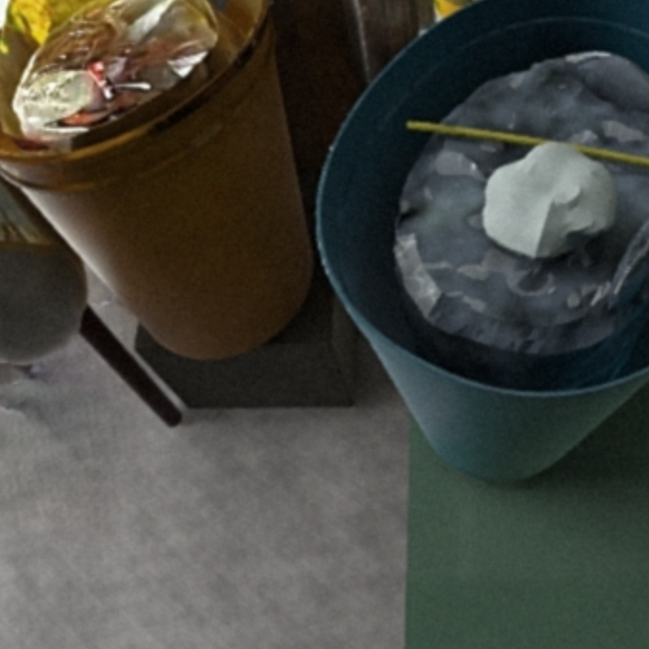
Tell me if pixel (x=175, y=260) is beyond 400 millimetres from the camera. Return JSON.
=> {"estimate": true}
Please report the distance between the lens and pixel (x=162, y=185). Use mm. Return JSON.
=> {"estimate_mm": 892}
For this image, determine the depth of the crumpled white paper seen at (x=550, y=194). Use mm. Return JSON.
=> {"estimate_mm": 336}
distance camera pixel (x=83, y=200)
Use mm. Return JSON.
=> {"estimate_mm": 892}
